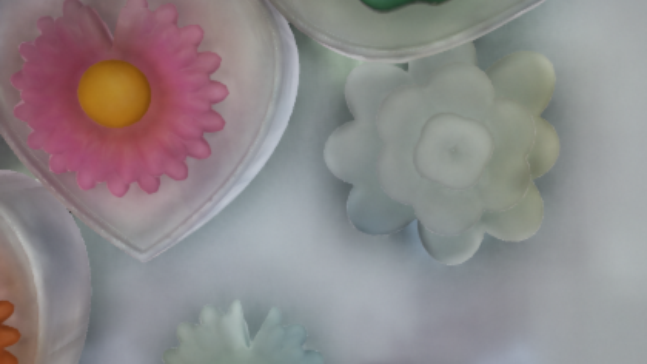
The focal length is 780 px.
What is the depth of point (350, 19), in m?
0.11
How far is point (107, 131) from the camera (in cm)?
11.1
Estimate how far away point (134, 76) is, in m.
0.11
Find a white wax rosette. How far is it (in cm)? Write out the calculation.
Pixel: (492, 133)
Opposite edges: (346, 122), (546, 172)
Apparent span = sqrt((546 - 346)**2 + (172 - 122)**2) = 206 px
Real span ~ 3.3 cm
Depth = focal length * real span / apparent span = 780 * 3.3 / 206 = 12.5 cm
